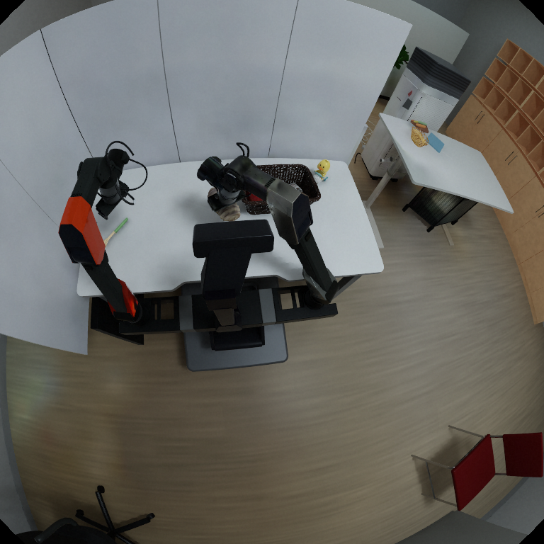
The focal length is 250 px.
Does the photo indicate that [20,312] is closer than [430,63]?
Yes

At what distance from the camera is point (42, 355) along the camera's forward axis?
1.206 m

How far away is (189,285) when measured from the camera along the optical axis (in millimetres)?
1276

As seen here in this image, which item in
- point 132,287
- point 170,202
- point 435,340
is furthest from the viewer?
point 435,340

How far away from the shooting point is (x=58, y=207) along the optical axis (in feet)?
2.088

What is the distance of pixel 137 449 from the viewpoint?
1.120m

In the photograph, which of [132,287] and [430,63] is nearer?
[132,287]

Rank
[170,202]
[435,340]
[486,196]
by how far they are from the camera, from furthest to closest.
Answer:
[435,340] → [486,196] → [170,202]

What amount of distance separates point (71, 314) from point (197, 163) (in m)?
0.807

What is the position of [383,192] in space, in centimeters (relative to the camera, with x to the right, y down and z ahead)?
(104.1, -74.4, 212.7)

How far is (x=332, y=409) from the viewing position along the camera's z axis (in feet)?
4.529

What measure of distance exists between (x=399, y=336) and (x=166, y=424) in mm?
1642

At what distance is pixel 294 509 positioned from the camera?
3.561 ft

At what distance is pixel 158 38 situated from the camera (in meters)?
0.484

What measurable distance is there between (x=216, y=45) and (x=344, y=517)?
8.174ft

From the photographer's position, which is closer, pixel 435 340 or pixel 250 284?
pixel 250 284

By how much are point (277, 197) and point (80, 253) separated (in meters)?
0.462

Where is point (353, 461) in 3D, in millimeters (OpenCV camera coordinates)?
(521, 1217, 1250)

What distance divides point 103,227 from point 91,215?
0.503 meters

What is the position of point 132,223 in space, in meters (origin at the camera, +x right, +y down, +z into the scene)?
(-0.545, -0.189, 0.871)

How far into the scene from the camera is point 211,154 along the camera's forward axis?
1007 mm

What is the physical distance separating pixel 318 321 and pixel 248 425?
0.785 meters

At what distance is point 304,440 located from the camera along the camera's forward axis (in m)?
1.288
